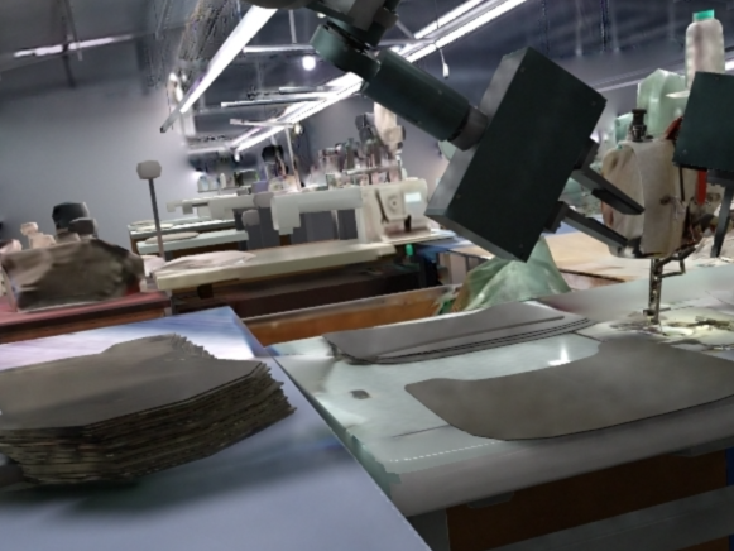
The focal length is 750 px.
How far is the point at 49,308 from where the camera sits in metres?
2.233

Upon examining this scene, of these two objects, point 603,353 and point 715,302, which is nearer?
point 603,353

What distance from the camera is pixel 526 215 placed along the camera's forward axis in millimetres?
617

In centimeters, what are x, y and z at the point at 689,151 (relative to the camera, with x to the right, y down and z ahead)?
(29.8, -11.5, 71.9)

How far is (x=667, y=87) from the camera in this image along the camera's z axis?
7.546 feet

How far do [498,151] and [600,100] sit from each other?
10.0cm

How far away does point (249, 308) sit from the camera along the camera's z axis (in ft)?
8.267

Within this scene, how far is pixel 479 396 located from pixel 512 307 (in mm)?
387

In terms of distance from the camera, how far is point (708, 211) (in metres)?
0.844

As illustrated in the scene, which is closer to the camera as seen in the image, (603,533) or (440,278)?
(603,533)

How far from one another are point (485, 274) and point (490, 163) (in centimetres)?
82.3

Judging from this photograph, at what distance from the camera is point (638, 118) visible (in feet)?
2.840

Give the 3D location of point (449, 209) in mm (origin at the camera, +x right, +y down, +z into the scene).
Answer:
(64, -52, 596)

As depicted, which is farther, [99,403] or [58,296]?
[58,296]

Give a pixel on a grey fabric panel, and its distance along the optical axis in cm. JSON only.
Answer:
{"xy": [632, 364], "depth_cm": 76.1}

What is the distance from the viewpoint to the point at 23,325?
201.1 cm

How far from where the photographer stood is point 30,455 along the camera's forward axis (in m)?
0.600
